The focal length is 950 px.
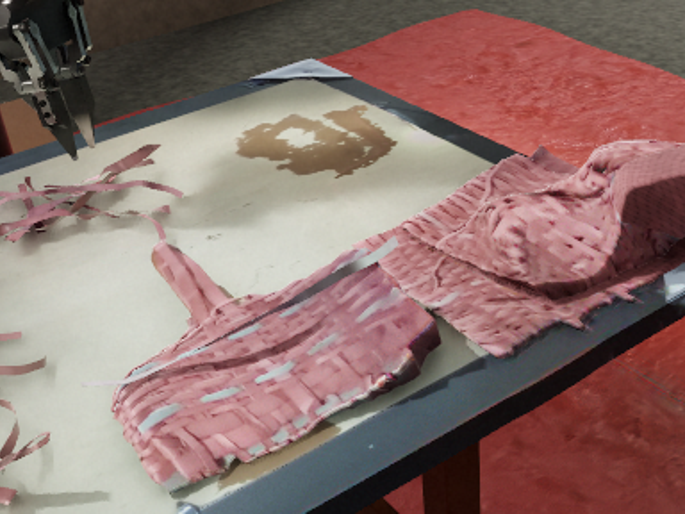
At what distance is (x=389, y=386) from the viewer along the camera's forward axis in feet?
2.007

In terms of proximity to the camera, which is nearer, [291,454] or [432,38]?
[291,454]

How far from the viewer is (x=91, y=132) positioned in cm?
80.9

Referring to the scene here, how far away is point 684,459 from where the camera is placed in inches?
49.53

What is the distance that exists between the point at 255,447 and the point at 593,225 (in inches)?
11.90

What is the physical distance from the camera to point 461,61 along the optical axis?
2510mm

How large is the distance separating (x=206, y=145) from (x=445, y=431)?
1.593ft

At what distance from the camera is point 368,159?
2.972 feet

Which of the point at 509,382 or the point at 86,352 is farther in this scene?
the point at 86,352

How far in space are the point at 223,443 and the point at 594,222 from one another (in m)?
0.320

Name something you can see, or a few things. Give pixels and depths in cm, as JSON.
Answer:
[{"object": "grey strip", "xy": [386, 248], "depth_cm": 65.9}, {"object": "pink strip", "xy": [0, 231], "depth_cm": 82.8}, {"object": "pink woven panel", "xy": [266, 406], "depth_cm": 59.9}]

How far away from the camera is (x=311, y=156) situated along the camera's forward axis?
92.3 cm

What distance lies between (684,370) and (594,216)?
791mm

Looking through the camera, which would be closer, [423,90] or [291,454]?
[291,454]

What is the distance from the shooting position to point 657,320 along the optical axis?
2.201ft

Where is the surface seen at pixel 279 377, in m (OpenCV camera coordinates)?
(-0.041, 0.078, 0.614)

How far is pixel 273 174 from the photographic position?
89.8 centimetres

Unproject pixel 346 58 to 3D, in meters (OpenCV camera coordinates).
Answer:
(0.012, -0.543, 2.597)
